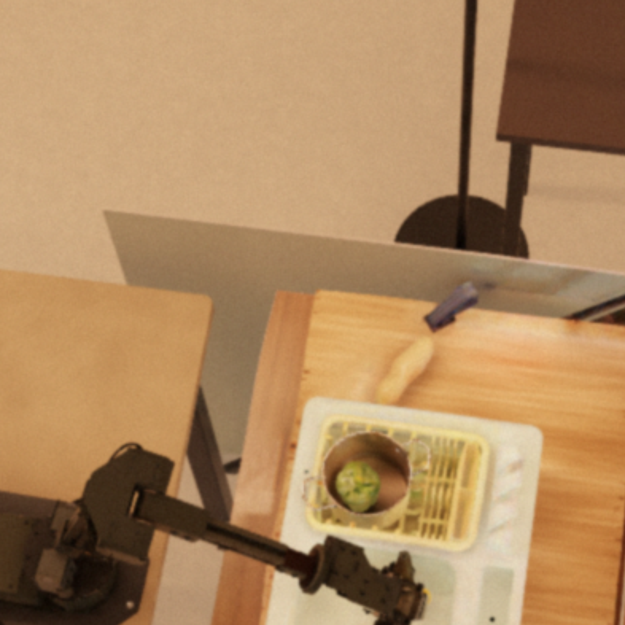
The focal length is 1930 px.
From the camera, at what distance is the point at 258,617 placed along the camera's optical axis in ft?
6.96

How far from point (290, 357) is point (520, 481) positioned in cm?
33.8

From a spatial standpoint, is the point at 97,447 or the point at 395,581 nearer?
the point at 395,581

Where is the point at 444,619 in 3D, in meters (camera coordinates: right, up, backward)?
(0.141, -0.329, -2.072)

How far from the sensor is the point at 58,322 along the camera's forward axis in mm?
2290

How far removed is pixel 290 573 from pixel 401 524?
0.873ft

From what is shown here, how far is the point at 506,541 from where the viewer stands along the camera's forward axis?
202.4 cm

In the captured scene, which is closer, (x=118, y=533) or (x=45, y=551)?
(x=118, y=533)

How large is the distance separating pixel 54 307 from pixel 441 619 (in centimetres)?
60.1

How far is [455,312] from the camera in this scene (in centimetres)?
221.5

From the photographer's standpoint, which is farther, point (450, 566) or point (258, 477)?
point (258, 477)

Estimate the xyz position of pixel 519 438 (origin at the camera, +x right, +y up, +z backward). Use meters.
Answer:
(0.224, -0.136, -2.090)

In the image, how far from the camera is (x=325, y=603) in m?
2.09

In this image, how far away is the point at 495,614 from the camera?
205.1 centimetres

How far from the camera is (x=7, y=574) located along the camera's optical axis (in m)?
2.11

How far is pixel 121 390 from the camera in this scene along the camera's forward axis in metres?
2.25

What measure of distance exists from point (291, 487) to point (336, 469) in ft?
0.23
